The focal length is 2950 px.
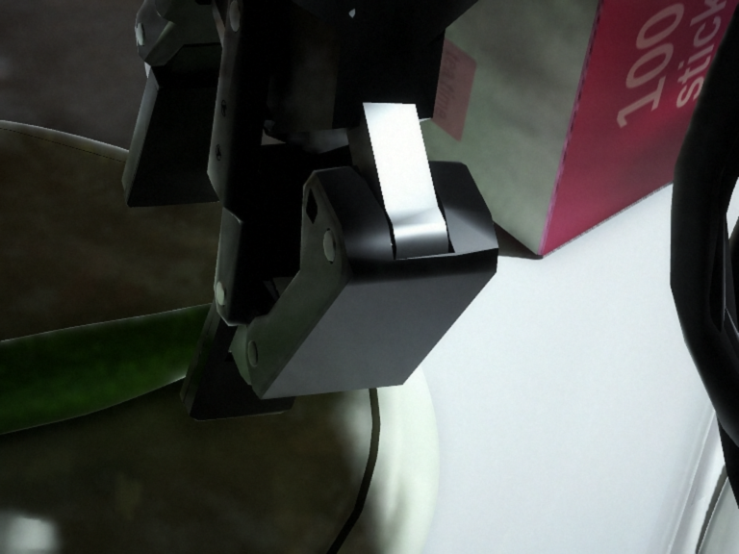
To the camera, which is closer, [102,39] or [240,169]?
[240,169]

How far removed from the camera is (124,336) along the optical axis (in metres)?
0.578

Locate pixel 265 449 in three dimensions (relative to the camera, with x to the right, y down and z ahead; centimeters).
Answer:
(-2.1, 3.4, 58.3)

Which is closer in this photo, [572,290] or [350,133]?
[350,133]

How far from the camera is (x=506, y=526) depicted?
1.932 feet

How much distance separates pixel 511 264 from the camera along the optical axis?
638 mm

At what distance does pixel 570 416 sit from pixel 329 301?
0.468 ft

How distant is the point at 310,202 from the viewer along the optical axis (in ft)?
1.591

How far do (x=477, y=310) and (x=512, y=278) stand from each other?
0.042 feet

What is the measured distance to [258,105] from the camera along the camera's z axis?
504 millimetres

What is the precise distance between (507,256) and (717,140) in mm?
377

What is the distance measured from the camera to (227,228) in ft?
1.725

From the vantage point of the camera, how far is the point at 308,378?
51.1cm

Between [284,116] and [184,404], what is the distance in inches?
3.95

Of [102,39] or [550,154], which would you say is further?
[102,39]

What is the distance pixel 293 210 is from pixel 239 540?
80 millimetres

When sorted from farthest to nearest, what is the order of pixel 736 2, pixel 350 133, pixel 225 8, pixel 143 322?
pixel 736 2 → pixel 143 322 → pixel 225 8 → pixel 350 133

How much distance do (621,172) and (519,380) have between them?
5.6cm

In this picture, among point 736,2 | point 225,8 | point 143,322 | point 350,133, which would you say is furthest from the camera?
point 736,2

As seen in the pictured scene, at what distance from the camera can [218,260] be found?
0.532m

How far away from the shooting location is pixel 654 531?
605 millimetres

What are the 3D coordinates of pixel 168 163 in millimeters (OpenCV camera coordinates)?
(-40, -23, 588)

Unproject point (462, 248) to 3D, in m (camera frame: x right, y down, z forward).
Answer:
(0.015, -0.005, 0.477)
